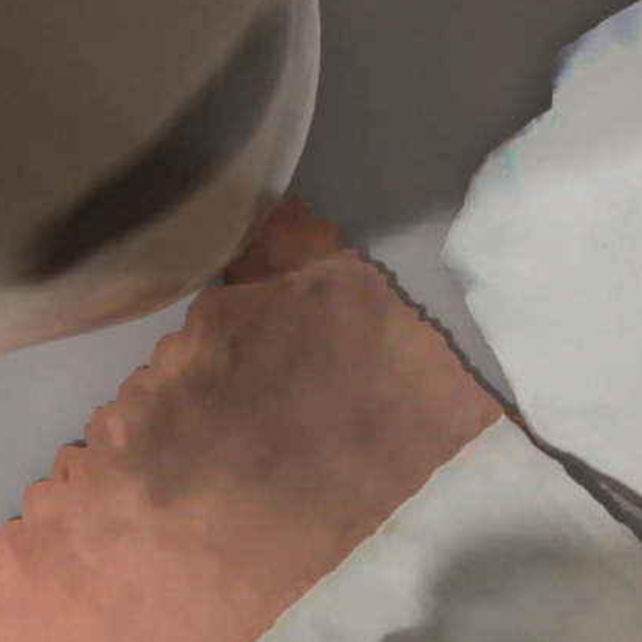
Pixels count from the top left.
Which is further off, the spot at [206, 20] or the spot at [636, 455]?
spot at [636, 455]
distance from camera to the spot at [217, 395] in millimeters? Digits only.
135
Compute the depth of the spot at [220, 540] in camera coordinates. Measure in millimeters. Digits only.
138
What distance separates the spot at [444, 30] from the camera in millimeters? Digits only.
127
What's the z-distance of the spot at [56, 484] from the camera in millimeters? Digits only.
140
